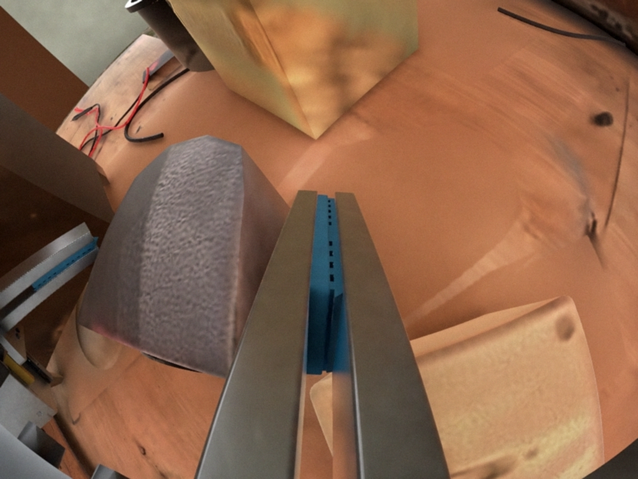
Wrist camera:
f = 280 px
- The spot at pixel (x=67, y=183) — how much sideways and how much up or down to line up (centimetres)? Use signs: + is right and up.
= (-21.5, +0.3)
- The spot at pixel (x=185, y=160) — how much sideways and how much up or down to line up (centimetres)? Use signs: + is right and up.
= (-6.6, +1.5)
- The spot at pixel (x=7, y=178) — how much sideways and how much up or down to line up (centimetres)? Positive means right and up.
= (-20.8, +2.6)
